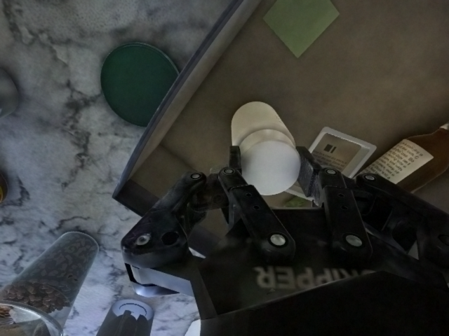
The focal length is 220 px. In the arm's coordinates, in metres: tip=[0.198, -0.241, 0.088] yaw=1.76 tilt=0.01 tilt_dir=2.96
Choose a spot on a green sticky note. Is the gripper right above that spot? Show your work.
Green sticky note: at (314, 18)
Spot straight below the gripper: (254, 125)
Offset right in the picture ≈ 0.053 m
Offset up in the picture ≈ 0.100 m
Picture right, in the arm's axes = (cos(yaw), sin(yaw)) = (cos(1.76), sin(1.76)) = (-0.188, 0.982)
Picture up, in the arm's axes = (-sin(yaw), cos(yaw)) = (-0.982, -0.188)
Move = offset right * picture right + offset up * picture up = 0.053 * (-0.188, 0.982) + 0.100 * (-0.982, -0.188) = (-0.108, 0.033) m
Target = tip + move = (0.198, -0.241) + (-0.108, 0.033) = (0.090, -0.208) m
Length of the move = sqrt((-0.108)^2 + 0.033^2) = 0.113 m
Lined up (within 0.02 m)? 0.113 >= 0.02, so no
